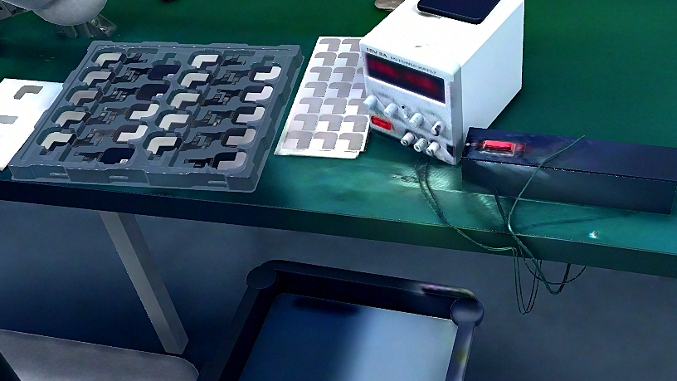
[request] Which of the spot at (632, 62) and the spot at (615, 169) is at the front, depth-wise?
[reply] The spot at (615, 169).
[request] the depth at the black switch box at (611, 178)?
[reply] Roughly 0.921 metres.
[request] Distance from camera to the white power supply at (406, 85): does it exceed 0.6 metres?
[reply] Yes.
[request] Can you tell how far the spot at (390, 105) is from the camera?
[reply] Roughly 1.023 metres.
